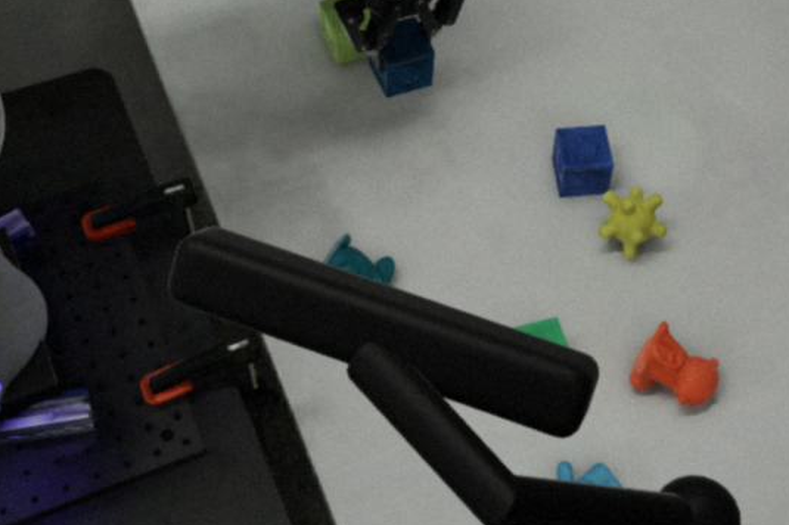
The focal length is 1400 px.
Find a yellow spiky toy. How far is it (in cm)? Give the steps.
Location: (628, 216)
Endpoints: (632, 188), (632, 258)
Apparent size = 258 - 188 = 70 px
Physical size ≈ 7.3 cm
Distance from the camera = focal length × physical size / apparent size = 1400 × 7.3 / 70 = 146.0 cm
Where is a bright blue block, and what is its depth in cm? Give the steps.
Location: (574, 151)
Endpoints: (579, 127), (585, 195)
Apparent size = √((585 - 579)² + (195 - 127)²) = 68 px
Physical size ≈ 7.5 cm
Distance from the camera = focal length × physical size / apparent size = 1400 × 7.5 / 68 = 154.4 cm
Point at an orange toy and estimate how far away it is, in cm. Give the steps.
Location: (674, 362)
Endpoints: (641, 348), (709, 398)
Apparent size = √((709 - 641)² + (398 - 348)²) = 84 px
Physical size ≈ 8.2 cm
Distance from the camera = focal length × physical size / apparent size = 1400 × 8.2 / 84 = 136.7 cm
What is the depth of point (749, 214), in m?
1.517
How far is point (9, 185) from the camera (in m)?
1.330
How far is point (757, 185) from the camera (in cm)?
154.1
